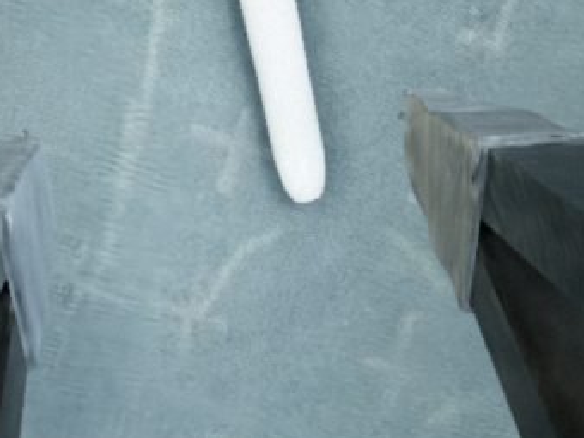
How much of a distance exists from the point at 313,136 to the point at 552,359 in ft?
0.441

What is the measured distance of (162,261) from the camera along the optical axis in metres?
0.257

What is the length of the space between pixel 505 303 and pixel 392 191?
143mm

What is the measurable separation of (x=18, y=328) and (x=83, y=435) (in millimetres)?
140

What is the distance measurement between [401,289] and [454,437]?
4.3 cm

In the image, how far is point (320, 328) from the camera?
270 millimetres

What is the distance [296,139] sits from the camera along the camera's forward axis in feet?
0.813

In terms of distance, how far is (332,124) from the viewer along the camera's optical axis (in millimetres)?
261

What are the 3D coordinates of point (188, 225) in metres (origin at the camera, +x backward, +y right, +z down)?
(-0.257, -0.024, 0.002)

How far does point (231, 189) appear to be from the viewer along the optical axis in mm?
258

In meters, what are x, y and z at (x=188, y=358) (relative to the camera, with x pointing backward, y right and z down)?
(-0.264, -0.025, 0.033)

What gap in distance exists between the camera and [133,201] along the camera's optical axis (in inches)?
9.96

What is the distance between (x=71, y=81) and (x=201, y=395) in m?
0.080

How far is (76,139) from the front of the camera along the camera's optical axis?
0.810 feet

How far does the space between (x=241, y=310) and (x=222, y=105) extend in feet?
0.159

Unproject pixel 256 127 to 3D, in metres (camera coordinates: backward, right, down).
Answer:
(-0.257, -0.008, -0.021)

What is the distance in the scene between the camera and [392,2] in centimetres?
25.9

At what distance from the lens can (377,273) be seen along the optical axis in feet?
0.890
